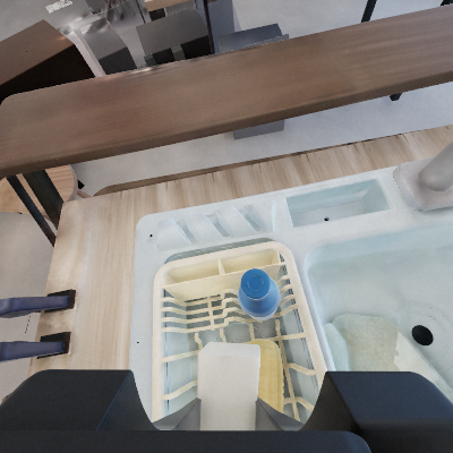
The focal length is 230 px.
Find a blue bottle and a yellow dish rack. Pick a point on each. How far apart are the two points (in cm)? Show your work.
Blue bottle: at (264, 291), depth: about 12.7 cm
Yellow dish rack: at (176, 281), depth: about 23.5 cm
Gap across the image: about 7.7 cm
Depth gap = 23.5 - 12.7 = 10.8 cm
Distance = sqrt(gap across the image^2 + depth gap^2) = sqrt(7.7^2 + 10.8^2) = 13.3 cm
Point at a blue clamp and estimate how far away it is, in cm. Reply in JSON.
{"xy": [50, 306], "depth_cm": 27.5}
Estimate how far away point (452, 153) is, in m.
0.181
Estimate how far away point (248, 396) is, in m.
0.122
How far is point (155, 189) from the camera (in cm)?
36.5
